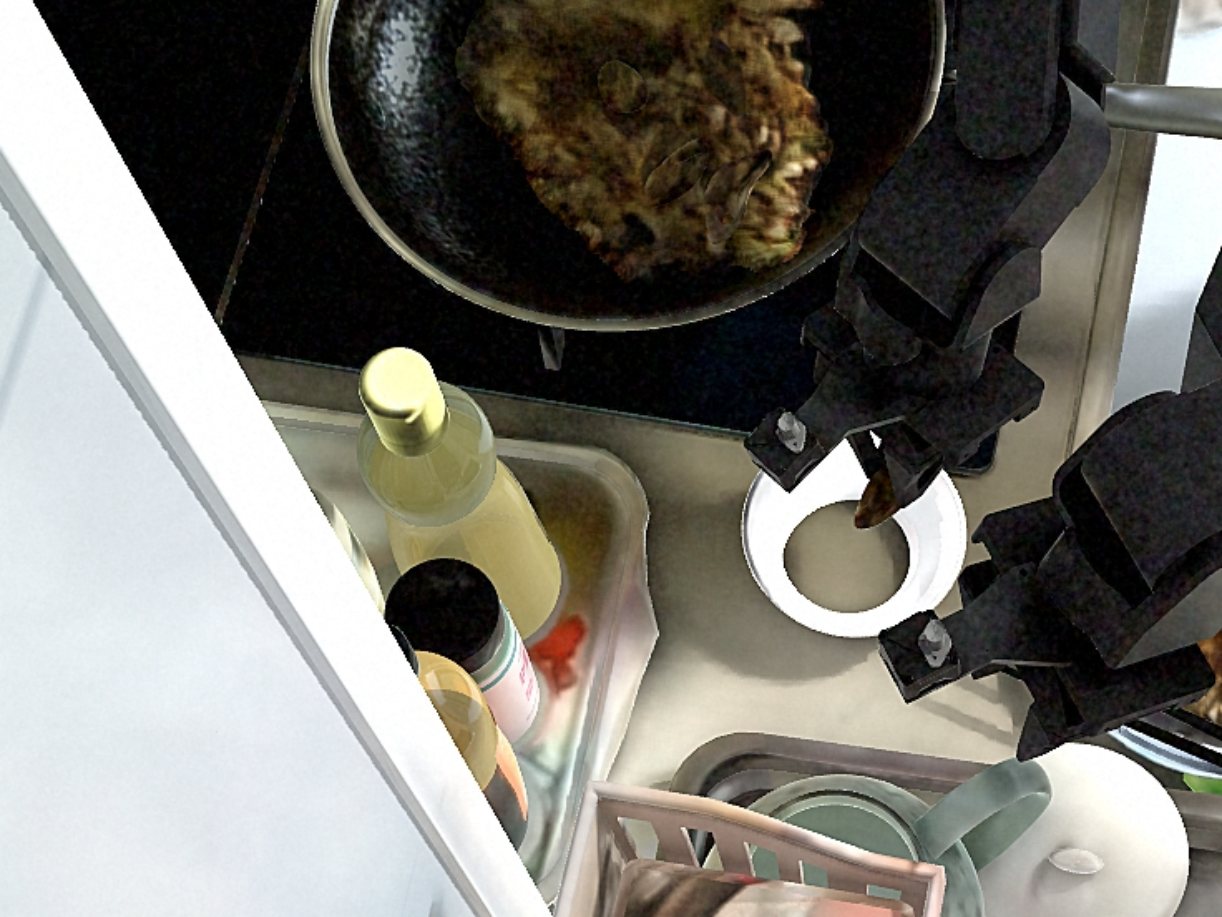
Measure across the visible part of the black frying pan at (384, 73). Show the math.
True span: about 31.7 cm
Edges: (313, 107), (934, 107)
Span in the image = 934 - 313 = 621 px
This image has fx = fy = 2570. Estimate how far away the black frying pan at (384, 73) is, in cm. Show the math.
Depth = focal length * true span / span in the image = 2570 * 31.7 / 621 = 131.2 cm
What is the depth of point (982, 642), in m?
1.03
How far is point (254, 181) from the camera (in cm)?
148.0
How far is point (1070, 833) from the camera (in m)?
1.23
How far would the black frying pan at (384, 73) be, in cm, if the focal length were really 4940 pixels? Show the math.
Depth = focal length * true span / span in the image = 4940 * 31.7 / 621 = 252.2 cm
